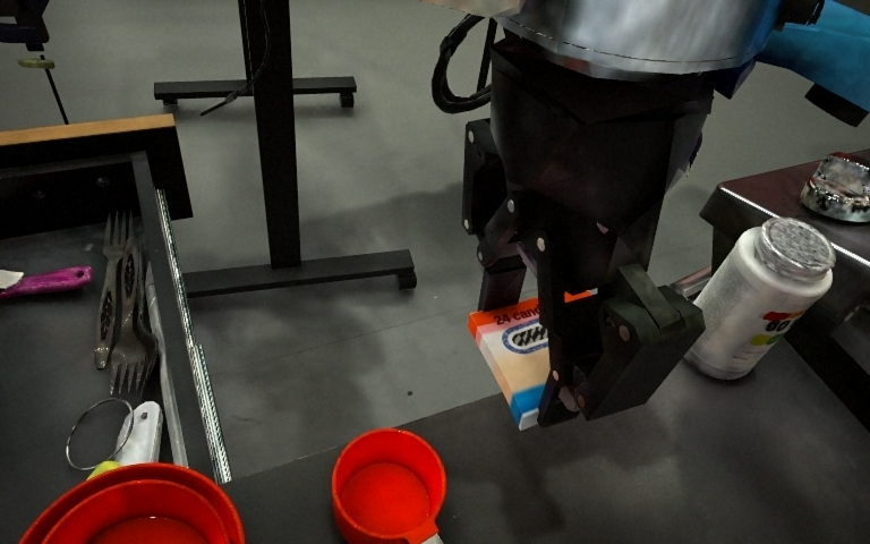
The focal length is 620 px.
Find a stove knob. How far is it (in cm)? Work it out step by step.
Location: (841, 188)
Opposite edges: (834, 153), (834, 223)
Size in pixels = 223 - 153 = 70 px
Physical size ~ 4.9 cm
Depth = focal length * physical size / size in pixels = 620 * 4.9 / 70 = 43.4 cm
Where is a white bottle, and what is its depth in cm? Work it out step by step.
Location: (751, 306)
Opposite edges: (688, 361), (816, 229)
Size in pixels = sqrt((816 - 688)**2 + (361 - 229)**2) = 184 px
Physical size ~ 10.8 cm
Depth = focal length * physical size / size in pixels = 620 * 10.8 / 184 = 36.4 cm
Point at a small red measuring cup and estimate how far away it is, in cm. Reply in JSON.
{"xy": [385, 479], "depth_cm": 32.3}
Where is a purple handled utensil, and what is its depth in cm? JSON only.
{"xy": [36, 285], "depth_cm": 51.3}
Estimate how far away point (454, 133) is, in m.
1.967
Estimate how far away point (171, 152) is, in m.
0.579
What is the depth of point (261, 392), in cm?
128.3
